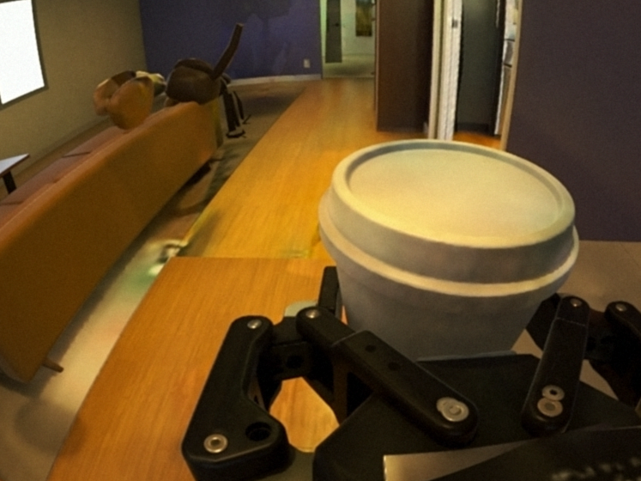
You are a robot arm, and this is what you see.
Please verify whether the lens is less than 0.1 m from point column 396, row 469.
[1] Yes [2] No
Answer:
[1] Yes
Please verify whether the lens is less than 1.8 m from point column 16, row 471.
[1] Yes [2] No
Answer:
[1] Yes
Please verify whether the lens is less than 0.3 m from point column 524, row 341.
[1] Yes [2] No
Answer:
[1] Yes
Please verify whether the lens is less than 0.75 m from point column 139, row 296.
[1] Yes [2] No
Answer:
[2] No
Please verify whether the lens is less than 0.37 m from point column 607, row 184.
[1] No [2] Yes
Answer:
[1] No
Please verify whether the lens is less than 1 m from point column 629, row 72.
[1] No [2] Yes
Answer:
[2] Yes
